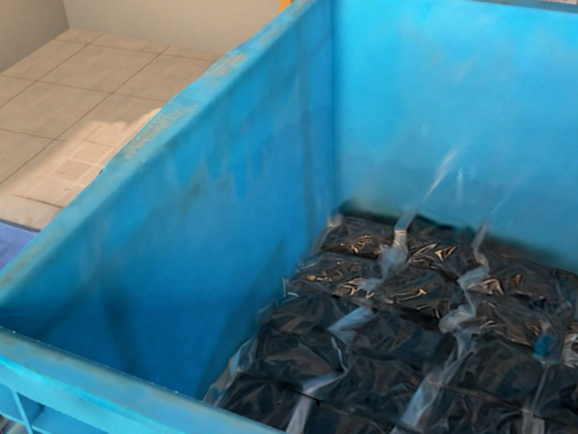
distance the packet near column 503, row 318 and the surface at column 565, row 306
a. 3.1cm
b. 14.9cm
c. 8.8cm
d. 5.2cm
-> d
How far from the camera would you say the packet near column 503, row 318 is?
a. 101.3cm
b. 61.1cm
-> b
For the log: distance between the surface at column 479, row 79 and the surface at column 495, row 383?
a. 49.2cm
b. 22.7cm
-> b
